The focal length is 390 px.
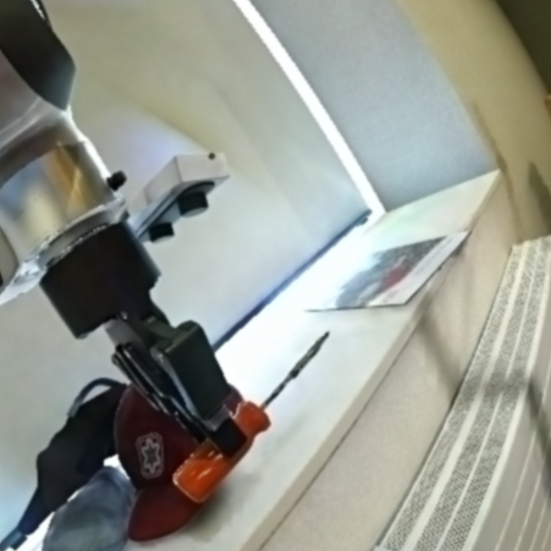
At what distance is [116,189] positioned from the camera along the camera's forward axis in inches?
9.20

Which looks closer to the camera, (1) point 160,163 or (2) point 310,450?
(2) point 310,450

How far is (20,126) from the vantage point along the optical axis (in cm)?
15.9

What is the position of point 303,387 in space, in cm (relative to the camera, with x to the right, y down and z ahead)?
(3.5, 14.1, 47.6)

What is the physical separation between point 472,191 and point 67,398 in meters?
0.960

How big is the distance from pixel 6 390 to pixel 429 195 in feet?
3.704

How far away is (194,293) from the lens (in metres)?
0.751

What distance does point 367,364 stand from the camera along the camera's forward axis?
17.12 inches

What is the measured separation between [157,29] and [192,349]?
94.8cm

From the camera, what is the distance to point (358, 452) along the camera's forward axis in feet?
1.278

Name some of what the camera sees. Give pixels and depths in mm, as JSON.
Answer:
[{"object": "printed paper", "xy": [378, 279], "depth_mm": 664}, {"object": "black cap", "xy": [64, 453], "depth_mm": 425}, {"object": "orange screwdriver", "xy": [199, 486], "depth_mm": 238}, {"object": "blue-grey cap", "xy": [87, 528], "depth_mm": 338}]

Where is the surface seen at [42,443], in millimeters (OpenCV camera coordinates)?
(-391, 265, 522)

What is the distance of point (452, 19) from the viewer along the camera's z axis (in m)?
1.129

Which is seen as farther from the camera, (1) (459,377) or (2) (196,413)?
(1) (459,377)

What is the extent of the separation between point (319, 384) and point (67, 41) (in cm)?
86.9

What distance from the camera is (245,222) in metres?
0.862

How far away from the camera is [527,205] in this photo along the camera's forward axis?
3.393 ft

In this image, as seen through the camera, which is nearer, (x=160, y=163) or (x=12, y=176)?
(x=12, y=176)
